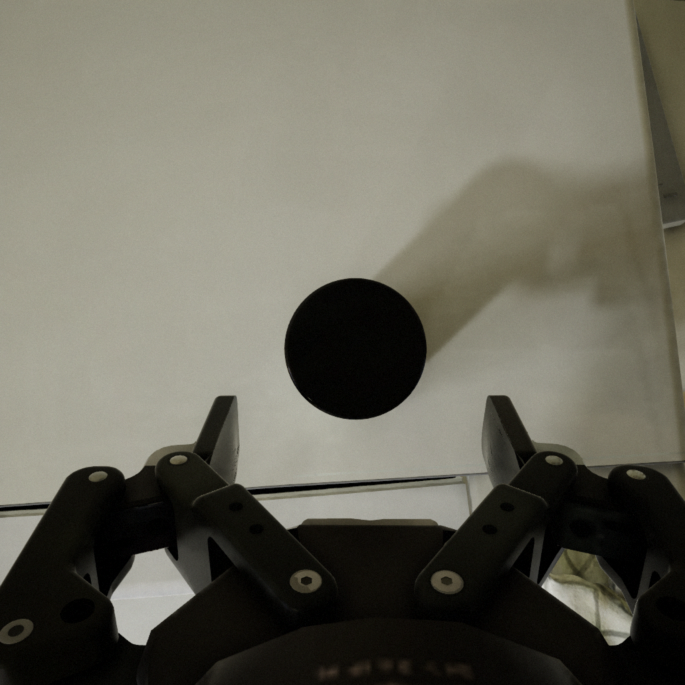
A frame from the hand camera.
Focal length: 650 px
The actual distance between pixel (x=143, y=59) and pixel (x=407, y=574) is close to 27 centimetres.
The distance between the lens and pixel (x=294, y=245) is 30 centimetres.
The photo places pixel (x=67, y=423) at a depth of 29 centimetres.
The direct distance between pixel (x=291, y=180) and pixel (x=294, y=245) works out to 3 centimetres.
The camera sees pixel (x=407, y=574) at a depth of 13 centimetres.
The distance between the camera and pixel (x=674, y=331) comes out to 29 centimetres.
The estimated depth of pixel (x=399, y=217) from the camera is 30 centimetres.
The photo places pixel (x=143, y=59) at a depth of 31 centimetres.
